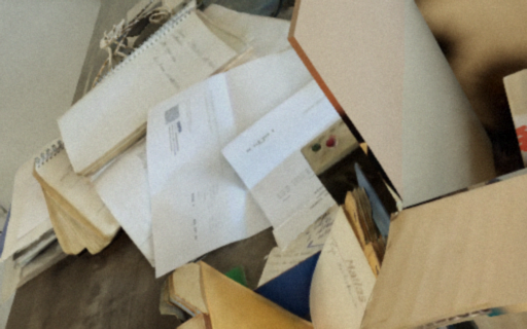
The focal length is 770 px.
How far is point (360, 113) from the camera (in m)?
0.340
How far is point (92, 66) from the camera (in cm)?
120.4
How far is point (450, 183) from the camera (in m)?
0.435
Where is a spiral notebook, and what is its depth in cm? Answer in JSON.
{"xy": [207, 52], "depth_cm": 85.4}
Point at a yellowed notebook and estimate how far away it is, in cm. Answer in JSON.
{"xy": [91, 204], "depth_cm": 79.0}
